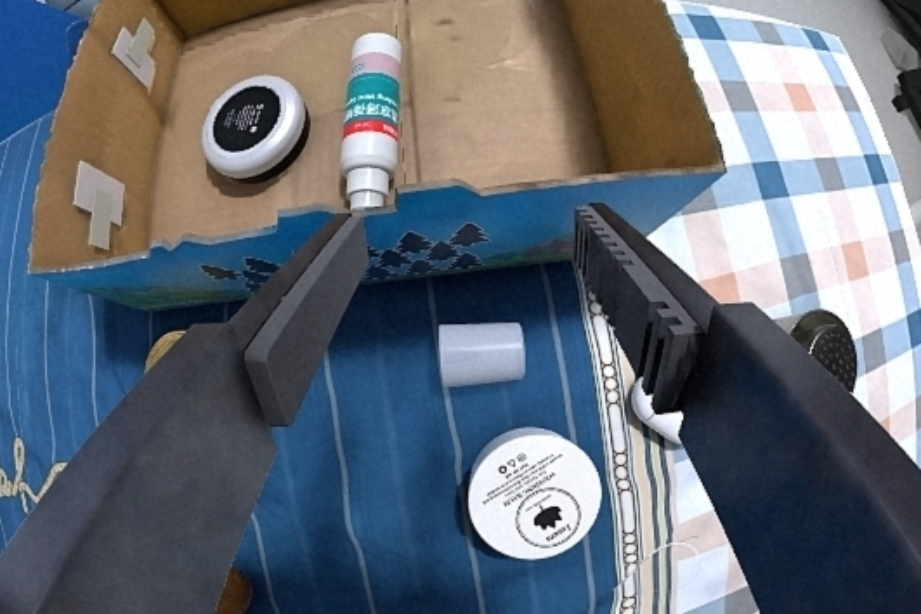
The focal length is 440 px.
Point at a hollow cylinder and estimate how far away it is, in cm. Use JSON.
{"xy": [470, 344], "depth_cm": 22.6}
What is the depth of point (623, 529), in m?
0.234
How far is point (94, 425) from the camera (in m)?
0.242
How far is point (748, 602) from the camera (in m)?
0.219
